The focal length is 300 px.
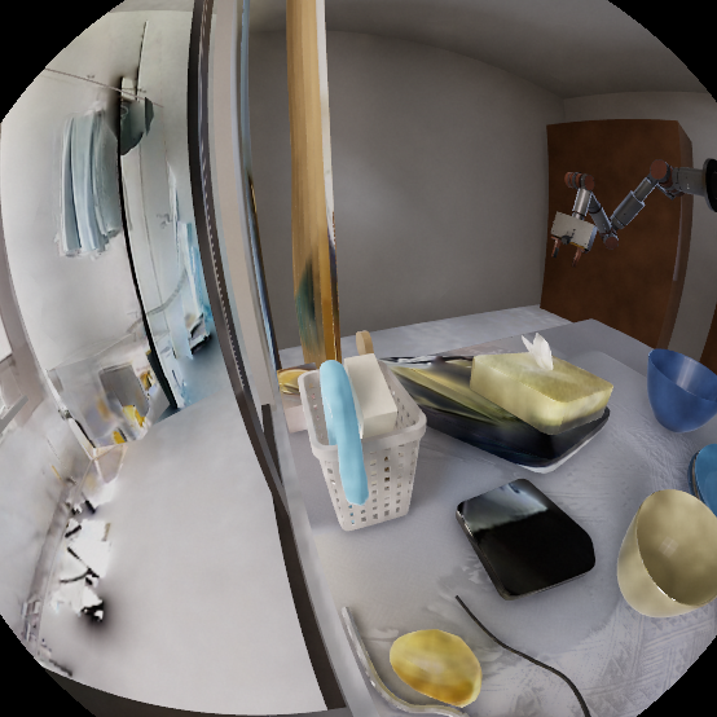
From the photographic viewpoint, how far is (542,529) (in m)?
0.21

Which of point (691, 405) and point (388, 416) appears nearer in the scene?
point (388, 416)

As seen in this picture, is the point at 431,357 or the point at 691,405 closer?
the point at 691,405

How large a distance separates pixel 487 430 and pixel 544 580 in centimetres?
18.5

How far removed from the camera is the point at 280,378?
0.44 m

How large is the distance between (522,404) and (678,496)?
0.710 ft

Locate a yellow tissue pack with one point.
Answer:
[546, 401]

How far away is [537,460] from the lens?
27.7 centimetres

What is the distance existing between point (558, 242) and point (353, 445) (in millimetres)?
1022

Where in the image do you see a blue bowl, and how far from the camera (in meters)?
[669, 373], 0.330 meters

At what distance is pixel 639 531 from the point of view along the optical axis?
0.529 ft

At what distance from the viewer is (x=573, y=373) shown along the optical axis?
0.32 meters

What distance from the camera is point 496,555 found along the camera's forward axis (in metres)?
0.20

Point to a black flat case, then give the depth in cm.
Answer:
(533,550), 19.1 cm

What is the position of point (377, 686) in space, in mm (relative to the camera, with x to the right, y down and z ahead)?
(11, 221, 118)

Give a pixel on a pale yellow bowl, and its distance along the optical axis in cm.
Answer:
[660, 524], 15.2 cm

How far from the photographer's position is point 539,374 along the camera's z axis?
328mm

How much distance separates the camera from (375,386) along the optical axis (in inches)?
7.68

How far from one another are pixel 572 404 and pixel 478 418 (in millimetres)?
117

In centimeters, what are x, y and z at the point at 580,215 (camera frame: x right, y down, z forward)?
(69.9, -46.3, 70.9)
